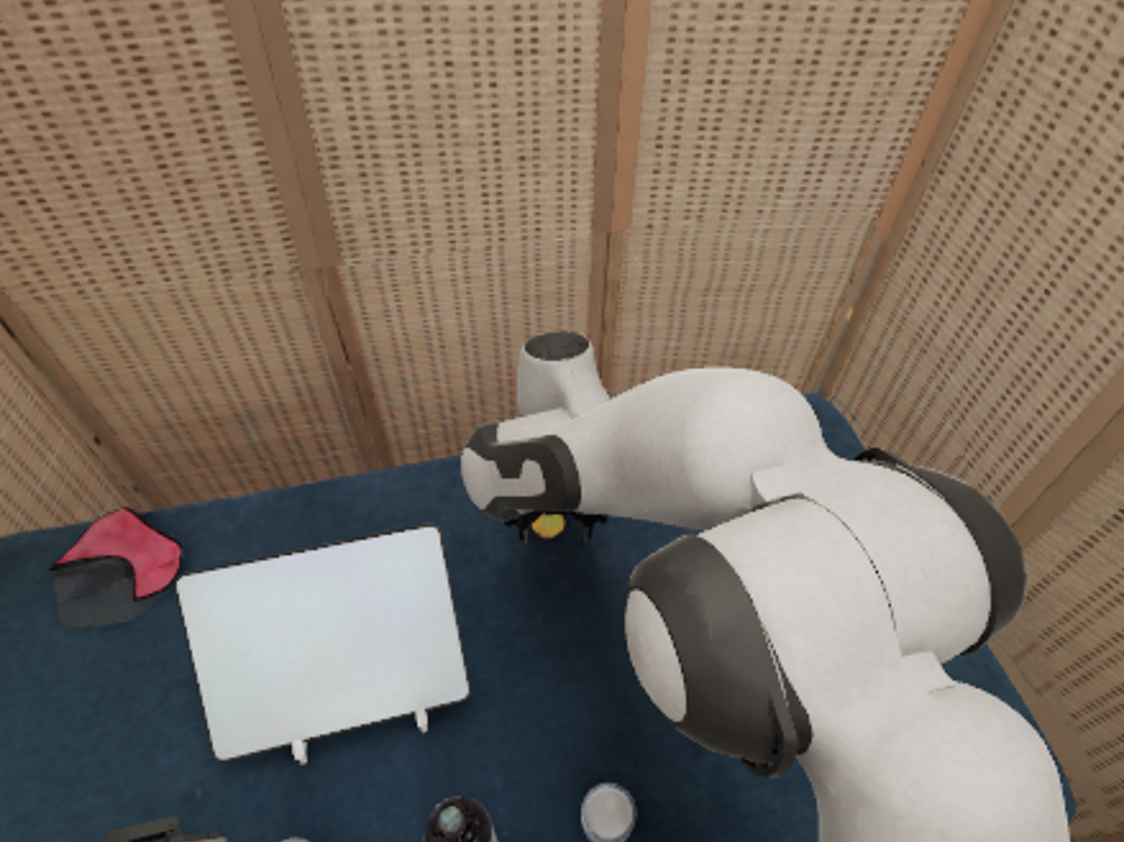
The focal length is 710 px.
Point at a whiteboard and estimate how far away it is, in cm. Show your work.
Location: (247, 628)
Endpoints: (192, 669), (457, 615)
Apparent span = √((457 − 192)² + (669 − 615)²) = 270 px
Real span ≈ 30.1 cm
Depth = focal length × real span ÷ apparent span = 710 × 30.1 ÷ 270 = 79.2 cm
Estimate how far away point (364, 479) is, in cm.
111.1
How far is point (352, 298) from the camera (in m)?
1.279
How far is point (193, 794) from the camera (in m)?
0.825
